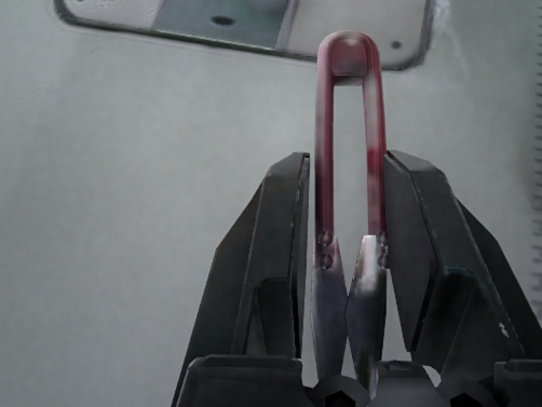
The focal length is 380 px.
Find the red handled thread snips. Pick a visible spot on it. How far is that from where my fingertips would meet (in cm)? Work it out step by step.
Where the fingertips would meet: at (348, 157), depth ~ 11.0 cm
Red handled thread snips: at (336, 323), depth ~ 9.3 cm
Ahead = object depth - fingertip depth = 9.3 - 11.0 = -1.7 cm
Right of the fingertips ~ -0.4 cm
Down from the fingertips ~ 4.1 cm
Distance = sqrt(ahead**2 + right**2 + down**2) = sqrt((-1.7)**2 + (-0.4)**2 + 4.1**2) = 4.5 cm
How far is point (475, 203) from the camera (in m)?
0.150
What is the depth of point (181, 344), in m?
0.138
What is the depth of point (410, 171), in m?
0.079
